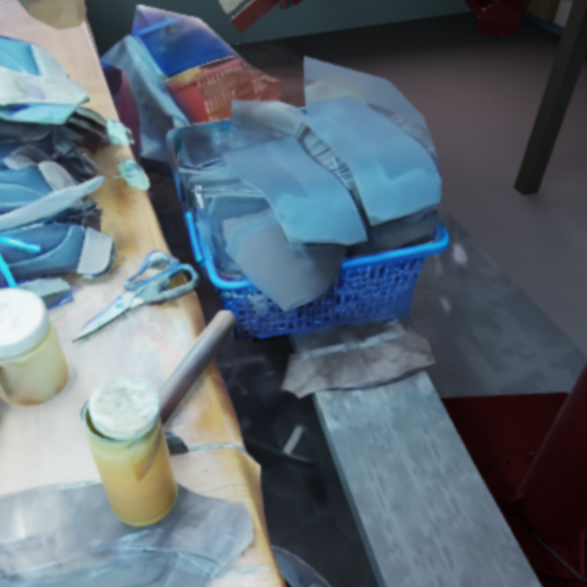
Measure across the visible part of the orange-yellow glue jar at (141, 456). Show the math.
Real size ≈ 5.9 cm
Opposite edges: (97, 468), (167, 450)
Size in pixels = sqrt((167 - 97)^2 + (468 - 450)^2) = 72 px
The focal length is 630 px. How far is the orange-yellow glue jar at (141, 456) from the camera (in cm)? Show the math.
Distance = focal length * real size / size in pixels = 630 * 5.9 / 72 = 51.6 cm
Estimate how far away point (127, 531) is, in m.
0.574
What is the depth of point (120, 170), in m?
1.013
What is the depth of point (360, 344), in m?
1.115
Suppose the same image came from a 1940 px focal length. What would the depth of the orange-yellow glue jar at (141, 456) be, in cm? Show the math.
Distance = focal length * real size / size in pixels = 1940 * 5.9 / 72 = 159.0 cm
